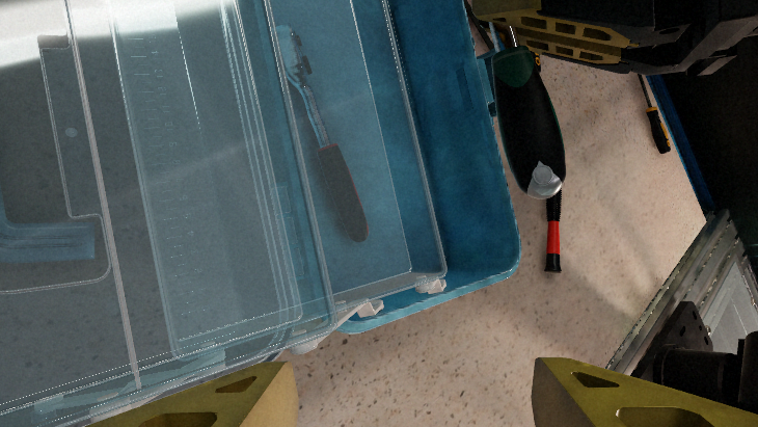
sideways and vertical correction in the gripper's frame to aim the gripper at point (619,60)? 8.9 centimetres right, then 4.7 centimetres up
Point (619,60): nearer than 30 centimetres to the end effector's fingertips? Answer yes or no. Yes
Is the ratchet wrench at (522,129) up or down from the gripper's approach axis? Up
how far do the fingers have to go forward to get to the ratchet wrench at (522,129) About 10.9 centimetres
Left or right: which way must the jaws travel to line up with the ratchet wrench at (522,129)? Right
